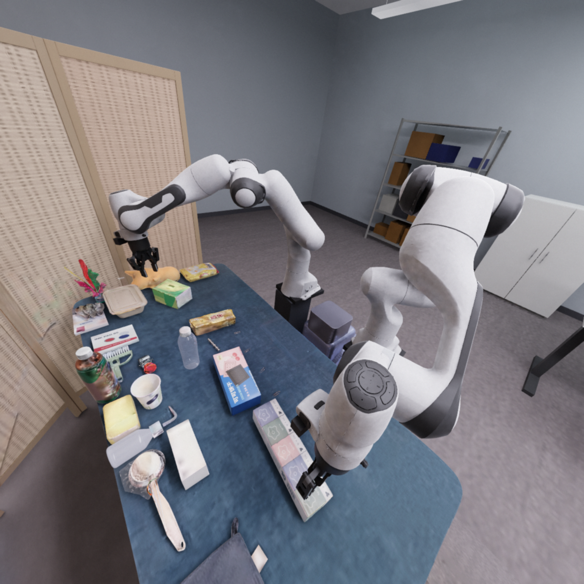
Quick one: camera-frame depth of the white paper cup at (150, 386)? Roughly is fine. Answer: 72 cm
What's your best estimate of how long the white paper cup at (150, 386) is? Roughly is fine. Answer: 10 cm
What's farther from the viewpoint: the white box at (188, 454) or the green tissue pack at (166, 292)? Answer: the green tissue pack
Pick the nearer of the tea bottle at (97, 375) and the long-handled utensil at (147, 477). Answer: the long-handled utensil
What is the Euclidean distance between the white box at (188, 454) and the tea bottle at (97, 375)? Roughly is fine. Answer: 32 cm
